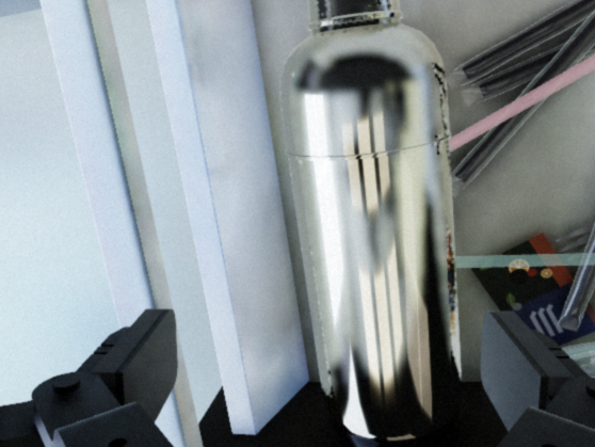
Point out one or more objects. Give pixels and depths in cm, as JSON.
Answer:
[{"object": "silver cocktail shaker", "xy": [388, 113], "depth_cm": 19.5}]

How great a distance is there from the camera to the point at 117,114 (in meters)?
0.18

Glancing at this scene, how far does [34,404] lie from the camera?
9.6 centimetres

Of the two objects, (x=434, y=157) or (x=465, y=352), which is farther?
(x=465, y=352)

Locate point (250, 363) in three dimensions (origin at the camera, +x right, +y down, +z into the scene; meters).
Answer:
(-0.024, 0.072, 0.278)

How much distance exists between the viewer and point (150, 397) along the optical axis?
0.13 meters

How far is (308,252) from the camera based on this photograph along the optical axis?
0.23m

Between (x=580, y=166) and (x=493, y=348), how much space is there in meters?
0.16

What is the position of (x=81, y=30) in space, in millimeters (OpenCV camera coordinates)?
(-71, -64, 169)

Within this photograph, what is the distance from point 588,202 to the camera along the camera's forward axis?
10.02 inches

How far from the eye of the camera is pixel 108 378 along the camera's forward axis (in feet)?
0.36

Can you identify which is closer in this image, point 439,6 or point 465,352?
point 439,6

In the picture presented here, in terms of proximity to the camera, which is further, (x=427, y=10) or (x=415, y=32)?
(x=427, y=10)

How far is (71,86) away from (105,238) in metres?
0.05

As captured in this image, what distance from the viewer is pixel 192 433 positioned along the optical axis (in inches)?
8.65

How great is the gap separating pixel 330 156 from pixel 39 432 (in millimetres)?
139

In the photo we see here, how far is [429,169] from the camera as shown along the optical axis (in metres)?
0.21

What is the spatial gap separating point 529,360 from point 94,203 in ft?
0.49
